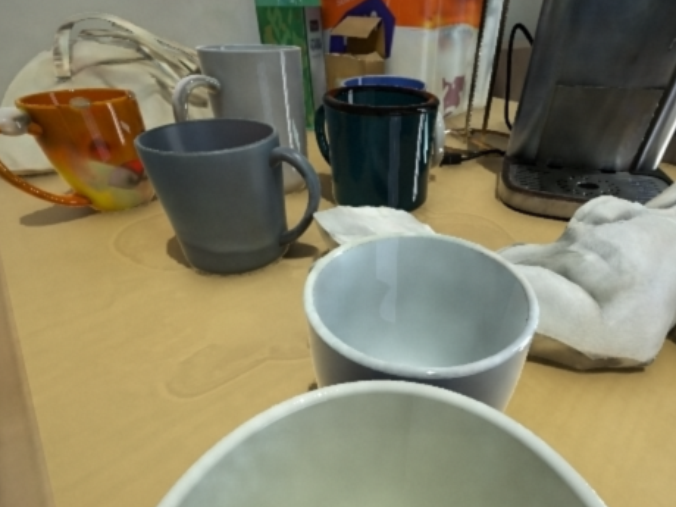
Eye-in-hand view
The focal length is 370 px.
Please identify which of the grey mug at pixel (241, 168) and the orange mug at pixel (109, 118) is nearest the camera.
The grey mug
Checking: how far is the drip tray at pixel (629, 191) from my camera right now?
34.1 centimeters
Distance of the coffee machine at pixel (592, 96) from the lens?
37.2 centimeters
